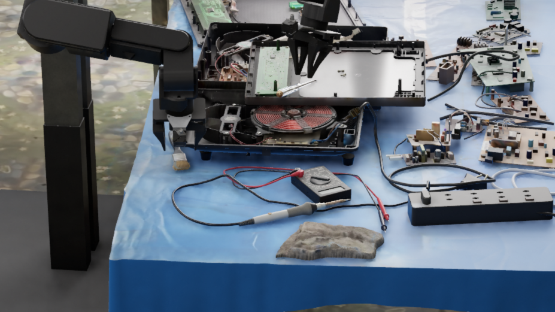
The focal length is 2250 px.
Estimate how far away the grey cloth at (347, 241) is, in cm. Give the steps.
Real size ≈ 18.3 cm
Opposite edges: (285, 241), (384, 241)
Size in pixels = 384 - 285 = 99 px
Depth = focal length × real size / size in pixels = 2250 × 18.3 / 99 = 415.9 cm
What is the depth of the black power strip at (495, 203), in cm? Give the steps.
Real size ≈ 27.5 cm
Opposite edges: (407, 208), (553, 201)
Size in pixels = √((553 - 407)² + (208 - 201)²) = 146 px
Depth = focal length × real size / size in pixels = 2250 × 27.5 / 146 = 423.8 cm
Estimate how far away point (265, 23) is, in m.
5.142
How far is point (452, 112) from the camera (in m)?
4.624
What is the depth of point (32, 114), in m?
6.319
